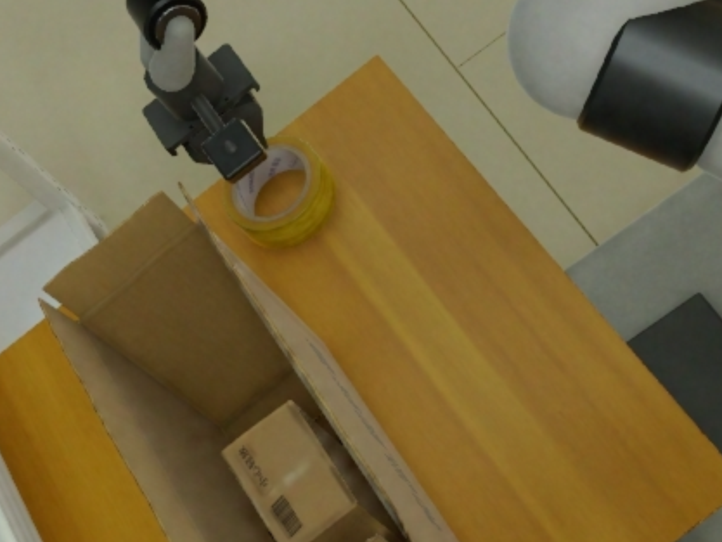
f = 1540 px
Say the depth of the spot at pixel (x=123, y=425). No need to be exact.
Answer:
1.1 meters
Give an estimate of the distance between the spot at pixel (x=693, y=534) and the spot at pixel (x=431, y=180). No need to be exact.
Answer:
0.5 meters
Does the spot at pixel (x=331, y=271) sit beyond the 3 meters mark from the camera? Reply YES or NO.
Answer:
NO
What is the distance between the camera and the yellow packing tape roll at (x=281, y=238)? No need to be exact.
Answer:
1.5 meters
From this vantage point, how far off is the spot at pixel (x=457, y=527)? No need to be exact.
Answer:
1.3 meters
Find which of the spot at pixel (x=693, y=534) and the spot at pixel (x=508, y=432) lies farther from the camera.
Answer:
The spot at pixel (x=693, y=534)
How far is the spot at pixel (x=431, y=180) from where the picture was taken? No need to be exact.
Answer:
1.5 meters
